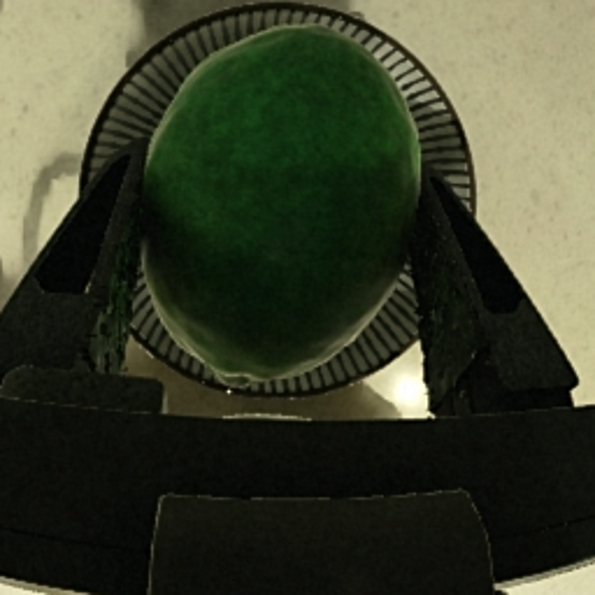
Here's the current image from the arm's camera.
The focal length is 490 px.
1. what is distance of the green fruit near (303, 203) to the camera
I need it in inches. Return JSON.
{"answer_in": 3.2}
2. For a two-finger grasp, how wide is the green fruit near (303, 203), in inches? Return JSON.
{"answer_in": 2.2}
